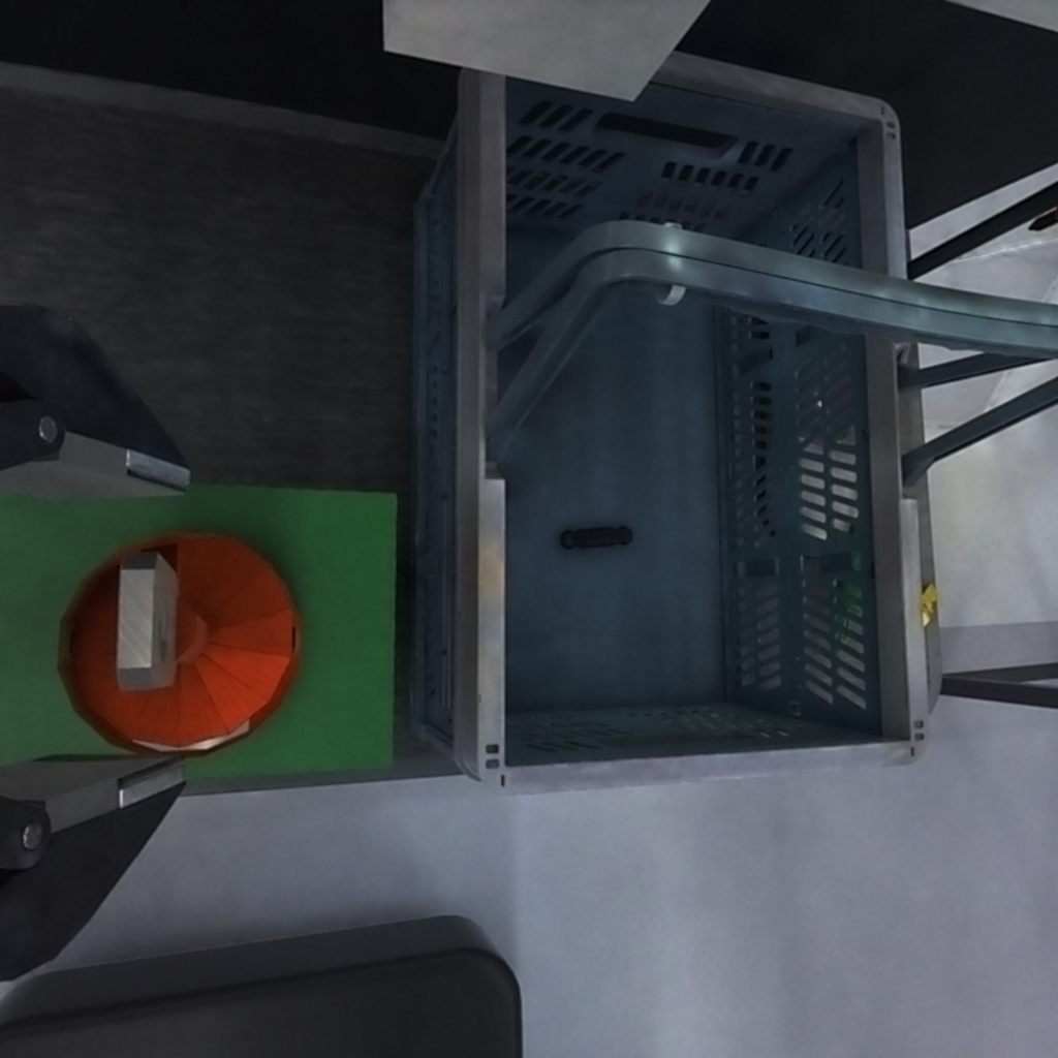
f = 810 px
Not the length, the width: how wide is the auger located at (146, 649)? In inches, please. Approximately 2.6 in.
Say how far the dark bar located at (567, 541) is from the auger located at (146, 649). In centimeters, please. It comes to 31.6 cm.
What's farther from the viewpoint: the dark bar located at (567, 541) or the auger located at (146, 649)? The dark bar is the more distant one.
